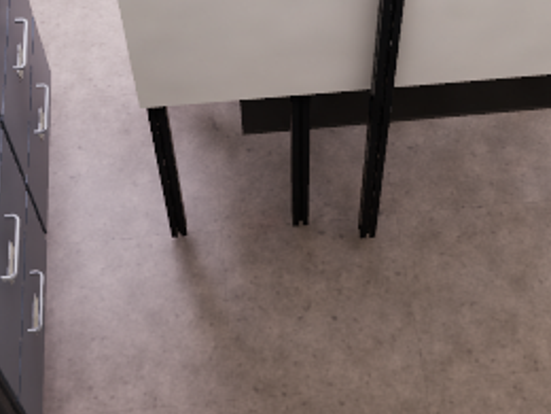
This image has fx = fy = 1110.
the spot at (x=361, y=132) distance from viewpoint: 9.8 feet
the spot at (x=513, y=328) depth from viewpoint: 8.9 feet
range to the spot at (x=463, y=402): 8.6 feet
camera-to-spot at (x=488, y=262) distance: 9.1 feet
distant one of the spot at (x=333, y=412), the spot at (x=64, y=111): The spot at (x=64, y=111)
measured distance the spot at (x=513, y=328) to the spot at (x=361, y=132): 2.2 feet
camera depth of the spot at (x=496, y=162): 9.6 feet
